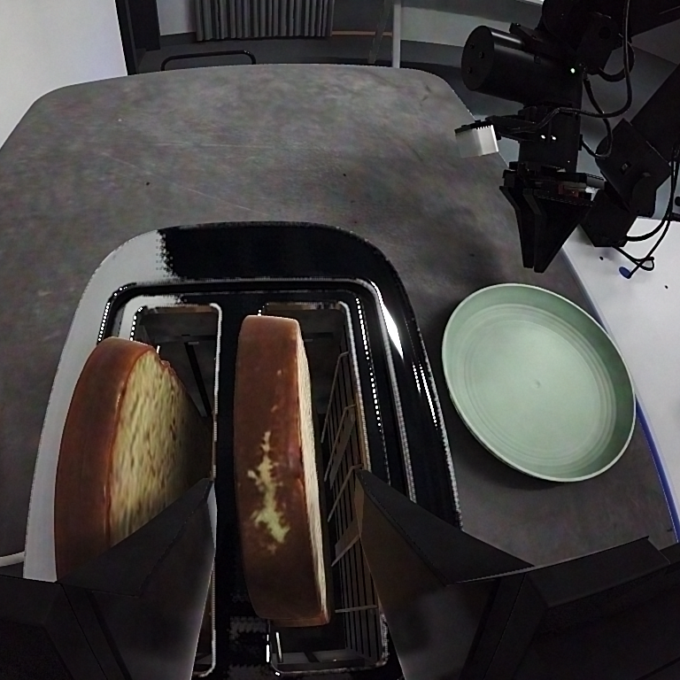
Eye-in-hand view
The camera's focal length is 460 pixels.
**Question:** How far must the fingertips go to be at the green plate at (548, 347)? Tell me briefly.
**Answer:** 36.8 centimetres away.

**Question:** I'd like to know the vertical offset, gripper frame, from my fingers' line to the white power cord. Tell me briefly.
**Answer:** Shift 14.2 centimetres down to line up.

**Question:** Determine whether the gripper is lined up with the spot at (99, 413) to a tolerance of 4 centimetres. (Y/N)
**Answer:** N

**Question:** Exercise: find the lateral displacement from the fingertips to the white power cord. Tell me briefly.
**Answer:** 19.3 centimetres to the left, approximately.

**Question:** Could you tell me the side and height adjustment to line the gripper up with the spot at (422, 375)? Tell me briefly.
**Answer:** Correction is 5.4 centimetres to the right and 1.3 centimetres up.

**Question:** Which way is the spot at (511, 422) from the fingertips, left or right, and how far? Tell me briefly.
**Answer:** 19.1 centimetres to the right, more or less.

**Question:** From the fingertips, how far forward (along the gripper axis) is the white power cord? Tell me briefly.
**Answer:** Roughly 10.6 centimetres.

